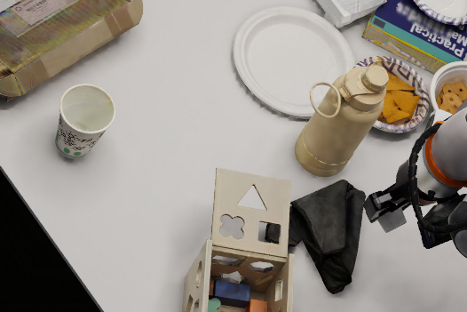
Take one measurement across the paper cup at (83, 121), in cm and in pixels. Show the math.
True span: about 8.5 cm
Edge pixels: (59, 102), (101, 136)
Span in pixels = sqrt((101 - 59)^2 + (136 - 102)^2) = 54 px
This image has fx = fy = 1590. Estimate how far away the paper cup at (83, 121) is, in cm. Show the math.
Depth = focal length * true span / span in pixels = 1590 * 8.5 / 54 = 250.3 cm
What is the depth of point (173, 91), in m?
2.675
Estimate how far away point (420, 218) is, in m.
2.155
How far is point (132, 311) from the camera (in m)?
2.453
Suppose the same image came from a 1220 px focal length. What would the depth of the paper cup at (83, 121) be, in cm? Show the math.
Depth = focal length * true span / span in pixels = 1220 * 8.5 / 54 = 192.0 cm
